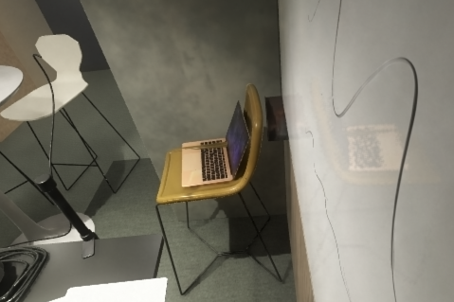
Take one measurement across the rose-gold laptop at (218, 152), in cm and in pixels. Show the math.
Real size: about 34.0 cm
Opposite edges: (182, 181), (248, 130)
Size in the image = sqrt((248 - 182)^2 + (181 - 130)^2) = 83 px
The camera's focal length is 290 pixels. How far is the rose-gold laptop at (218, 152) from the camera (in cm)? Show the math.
Depth = focal length * real size / size in the image = 290 * 34.0 / 83 = 118.8 cm
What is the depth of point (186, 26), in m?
1.161
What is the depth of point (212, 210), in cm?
192.5
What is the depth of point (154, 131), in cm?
150.2
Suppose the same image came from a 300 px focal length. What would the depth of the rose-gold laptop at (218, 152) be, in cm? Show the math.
Depth = focal length * real size / size in the image = 300 * 34.0 / 83 = 122.9 cm
